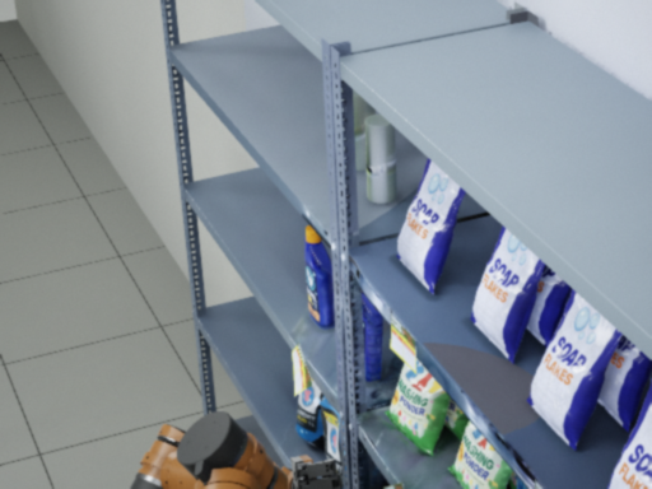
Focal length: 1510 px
Q1. Give the range difference of point (x=213, y=348) relative to point (x=404, y=376). Report lengths in metres.
A1. 1.07

Q2. Can you tell how far the price tag at (x=400, y=339) is from the camera? Report lengths in metres.
A2. 2.62

Q3. How far away does the white blue bag at (x=436, y=215) sit from the point where this was shot? Report lengths in metres.
A3. 2.66

Q4. Looking at this photo, would you say point (x=462, y=304) is nearer to the camera than point (x=566, y=344)?
A4. no

Q5. Could you tell me how far apart the white blue bag at (x=436, y=215) and the price tag at (x=400, y=339) really are? Report lengths in metres.
A5. 0.23

Q6. How distant is point (x=462, y=304) from point (x=213, y=348)? Report lengths in metres.
A6. 1.48

Q7. Estimate how far from the lens point (x=461, y=231) is. Report lengths in metres.
A7. 2.89

